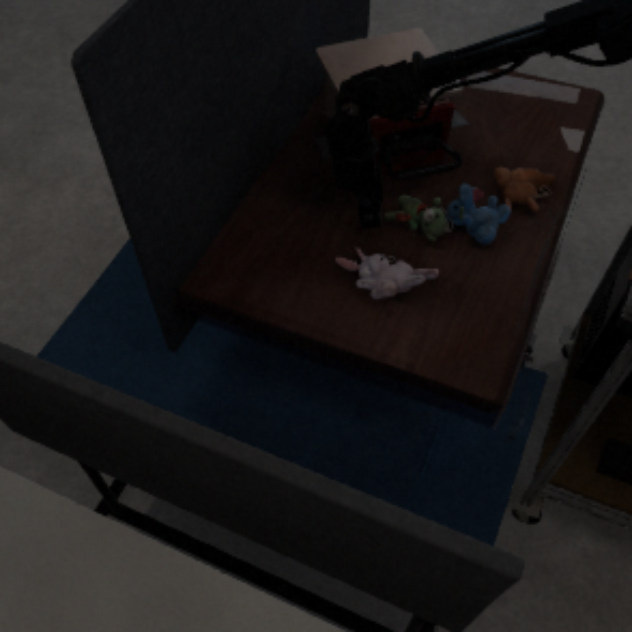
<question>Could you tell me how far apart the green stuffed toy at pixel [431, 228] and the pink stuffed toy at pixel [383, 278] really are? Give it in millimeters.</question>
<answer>102</answer>
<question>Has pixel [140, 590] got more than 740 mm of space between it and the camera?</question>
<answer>Nope</answer>
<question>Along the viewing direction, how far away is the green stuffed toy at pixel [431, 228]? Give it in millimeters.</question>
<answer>834</answer>
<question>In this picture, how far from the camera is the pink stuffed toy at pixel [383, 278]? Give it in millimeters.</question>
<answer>783</answer>
